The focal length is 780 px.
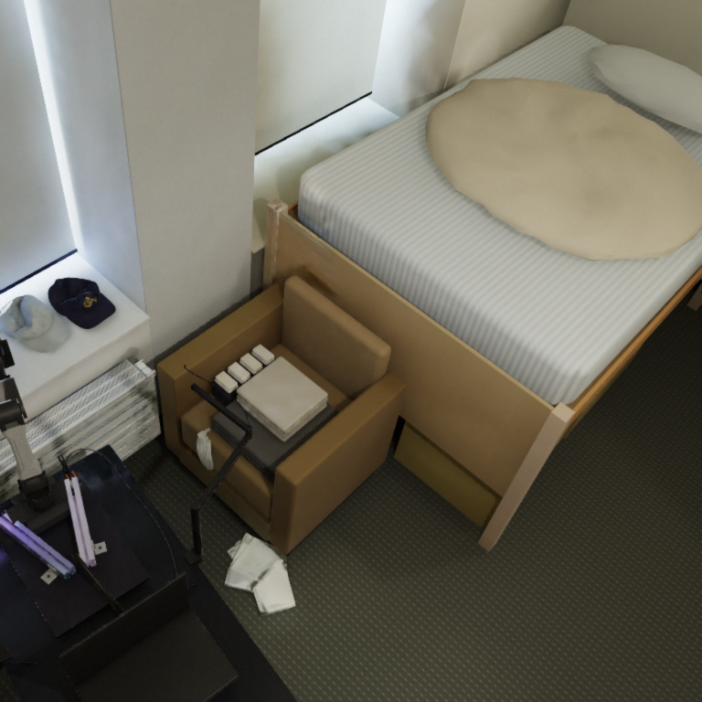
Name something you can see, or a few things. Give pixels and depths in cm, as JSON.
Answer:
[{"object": "white paper", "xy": [259, 577], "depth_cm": 320.5}, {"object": "light grey hat", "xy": [15, 324], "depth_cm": 287.7}, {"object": "open laptop computer", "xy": [156, 637], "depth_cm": 218.6}, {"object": "dark navy hat", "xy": [96, 309], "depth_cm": 296.3}]

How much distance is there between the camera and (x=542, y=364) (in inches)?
104.58

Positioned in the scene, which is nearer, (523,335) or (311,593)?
(523,335)

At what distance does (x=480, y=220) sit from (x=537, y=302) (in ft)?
1.43

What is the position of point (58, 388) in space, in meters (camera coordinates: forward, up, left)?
(2.870, -0.139, 1.071)

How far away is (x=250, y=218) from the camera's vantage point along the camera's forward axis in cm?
315.0

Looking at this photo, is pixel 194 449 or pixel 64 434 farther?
pixel 194 449

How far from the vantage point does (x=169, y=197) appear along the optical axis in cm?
269.8

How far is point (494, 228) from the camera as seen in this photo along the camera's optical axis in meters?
2.99

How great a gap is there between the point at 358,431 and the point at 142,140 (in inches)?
49.90

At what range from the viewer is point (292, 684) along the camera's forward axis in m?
2.97

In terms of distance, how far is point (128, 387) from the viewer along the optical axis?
2.99 m

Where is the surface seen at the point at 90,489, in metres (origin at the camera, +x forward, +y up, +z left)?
(2.565, -0.454, 0.852)

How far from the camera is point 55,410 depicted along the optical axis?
288.6cm

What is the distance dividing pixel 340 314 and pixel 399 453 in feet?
2.85

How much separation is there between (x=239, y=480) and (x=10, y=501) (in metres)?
0.86

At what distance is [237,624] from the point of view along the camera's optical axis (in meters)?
2.34
